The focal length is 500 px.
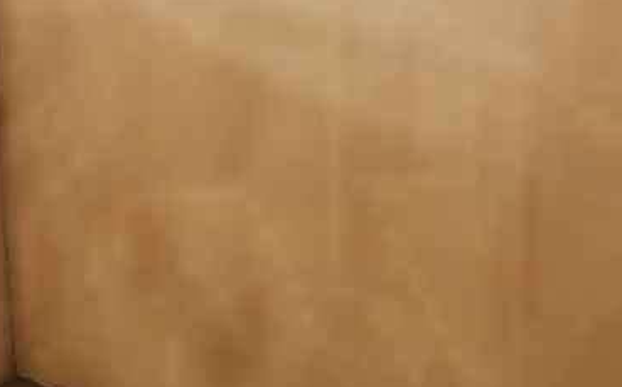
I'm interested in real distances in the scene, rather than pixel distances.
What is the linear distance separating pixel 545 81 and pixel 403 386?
0.075 meters

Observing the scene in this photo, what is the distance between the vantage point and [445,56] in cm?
10.5

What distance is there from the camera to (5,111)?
18.8 centimetres

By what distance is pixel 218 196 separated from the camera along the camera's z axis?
142 mm

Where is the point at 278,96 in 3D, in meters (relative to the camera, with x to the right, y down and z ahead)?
(-0.008, -0.025, 0.127)

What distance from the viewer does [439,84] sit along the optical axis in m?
0.107

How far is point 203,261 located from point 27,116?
9.3 centimetres

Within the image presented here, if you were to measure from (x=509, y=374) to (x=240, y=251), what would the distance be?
71 mm

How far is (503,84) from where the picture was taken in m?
0.101

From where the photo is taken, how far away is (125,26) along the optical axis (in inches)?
5.89

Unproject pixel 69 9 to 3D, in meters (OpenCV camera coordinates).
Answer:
(-0.082, -0.063, 0.161)

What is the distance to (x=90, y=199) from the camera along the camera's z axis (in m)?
0.170

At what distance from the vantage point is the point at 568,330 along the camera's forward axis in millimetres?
104

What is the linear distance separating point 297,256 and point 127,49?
8.3 cm

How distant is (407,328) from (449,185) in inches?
1.38

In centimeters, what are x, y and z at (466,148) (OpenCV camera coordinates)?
(3.3, -1.0, 10.7)

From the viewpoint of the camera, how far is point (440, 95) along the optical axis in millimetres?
107
